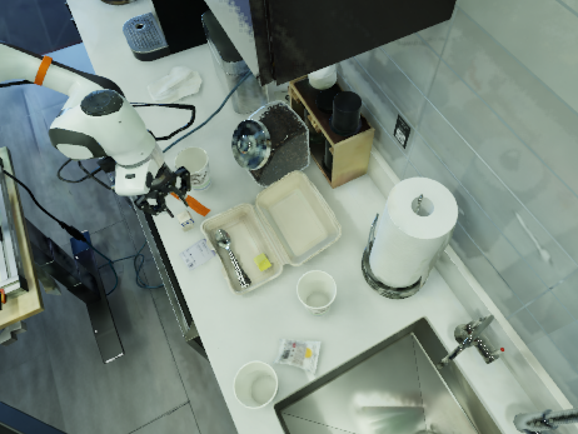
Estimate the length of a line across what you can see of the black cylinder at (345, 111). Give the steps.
True span ≈ 11.0 cm
Edges: (345, 91), (345, 136)
Span in pixels = 136 − 91 = 45 px
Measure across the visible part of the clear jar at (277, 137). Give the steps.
True span ≈ 21.1 cm
Edges: (277, 101), (277, 180)
Span in pixels = 180 − 101 = 79 px
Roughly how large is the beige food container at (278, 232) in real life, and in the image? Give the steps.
True span ≈ 31.3 cm
Edges: (220, 260), (326, 201)
Span in pixels = √((326 − 220)² + (260 − 201)²) = 121 px
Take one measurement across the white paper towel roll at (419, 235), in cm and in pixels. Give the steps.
True span ≈ 13.8 cm
Edges: (380, 223), (447, 244)
Span in pixels = √((447 − 380)² + (244 − 223)²) = 70 px
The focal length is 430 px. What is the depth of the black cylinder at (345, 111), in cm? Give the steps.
Depth = focal length × true span ÷ span in pixels = 430 × 11.0 ÷ 45 = 105.1 cm
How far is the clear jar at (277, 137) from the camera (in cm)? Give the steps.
Depth = focal length × true span ÷ span in pixels = 430 × 21.1 ÷ 79 = 114.8 cm
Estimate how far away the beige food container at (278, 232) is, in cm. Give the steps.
Depth = focal length × true span ÷ span in pixels = 430 × 31.3 ÷ 121 = 111.2 cm
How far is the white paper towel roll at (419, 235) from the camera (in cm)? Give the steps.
Depth = focal length × true span ÷ span in pixels = 430 × 13.8 ÷ 70 = 84.8 cm
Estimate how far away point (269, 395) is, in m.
0.95
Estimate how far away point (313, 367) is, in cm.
97.8
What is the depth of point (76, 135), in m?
0.79
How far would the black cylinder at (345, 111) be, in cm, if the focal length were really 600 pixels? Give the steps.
Depth = focal length × true span ÷ span in pixels = 600 × 11.0 ÷ 45 = 146.7 cm
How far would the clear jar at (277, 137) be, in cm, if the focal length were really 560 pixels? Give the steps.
Depth = focal length × true span ÷ span in pixels = 560 × 21.1 ÷ 79 = 149.6 cm
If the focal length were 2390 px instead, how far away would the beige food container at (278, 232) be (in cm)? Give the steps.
Depth = focal length × true span ÷ span in pixels = 2390 × 31.3 ÷ 121 = 618.2 cm
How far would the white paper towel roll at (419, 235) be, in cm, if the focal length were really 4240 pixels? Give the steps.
Depth = focal length × true span ÷ span in pixels = 4240 × 13.8 ÷ 70 = 835.9 cm
